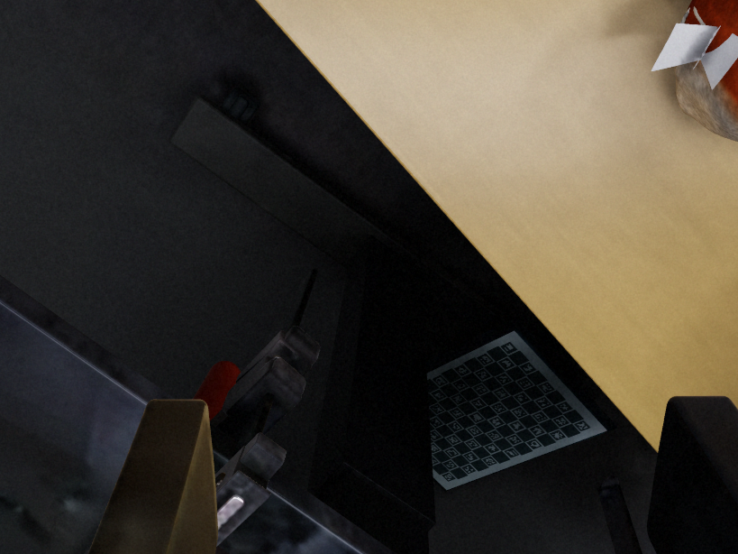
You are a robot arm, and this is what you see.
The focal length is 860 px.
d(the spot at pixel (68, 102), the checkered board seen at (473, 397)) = 0.681 m.
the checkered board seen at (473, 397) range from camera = 1.191 m.
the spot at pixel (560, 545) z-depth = 1.357 m.
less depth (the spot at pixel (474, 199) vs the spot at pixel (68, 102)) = The spot at pixel (474, 199).
